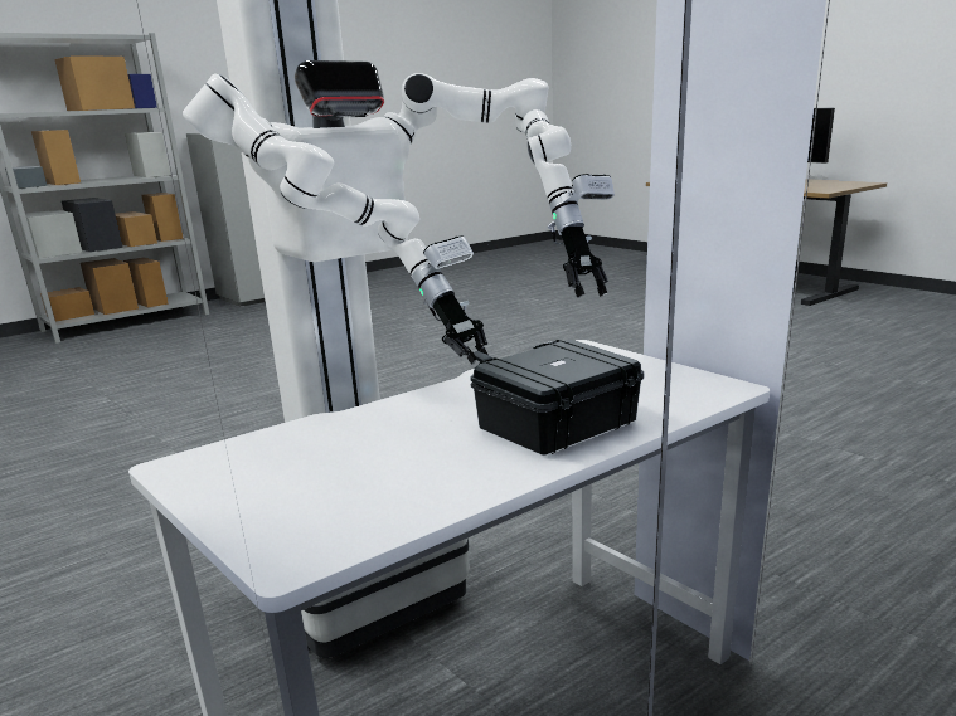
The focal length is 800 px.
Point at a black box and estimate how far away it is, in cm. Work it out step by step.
Location: (529, 385)
Edge pixels: (476, 408), (641, 385)
Apparent size = √((641 − 476)² + (408 − 385)²) = 167 px
Real size ≈ 31.9 cm
Depth = focal length × real size / apparent size = 800 × 31.9 / 167 = 152.8 cm
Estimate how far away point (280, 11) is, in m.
1.68
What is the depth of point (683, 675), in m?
2.02
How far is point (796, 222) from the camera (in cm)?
160.4
